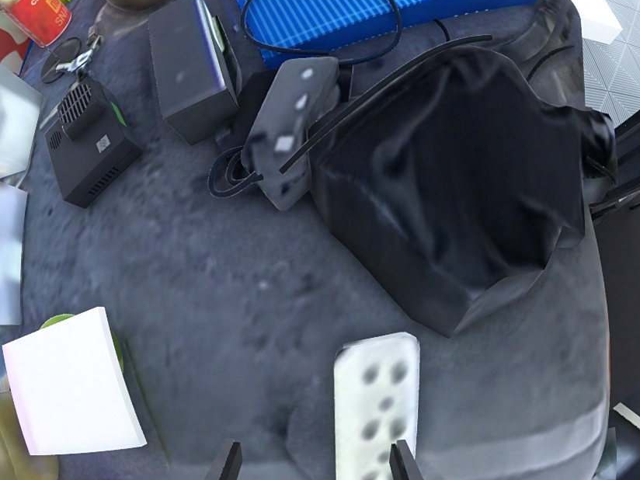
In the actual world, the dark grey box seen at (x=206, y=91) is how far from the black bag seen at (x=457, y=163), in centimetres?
15.8 centimetres
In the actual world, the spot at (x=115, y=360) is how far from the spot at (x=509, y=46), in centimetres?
38.1 centimetres
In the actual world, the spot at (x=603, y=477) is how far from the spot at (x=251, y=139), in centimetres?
79.9 centimetres
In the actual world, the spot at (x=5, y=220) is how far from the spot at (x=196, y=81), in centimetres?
23.2 centimetres
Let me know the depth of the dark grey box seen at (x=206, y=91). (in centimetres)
19.6 centimetres
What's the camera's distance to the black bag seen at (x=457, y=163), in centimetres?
16.4 centimetres
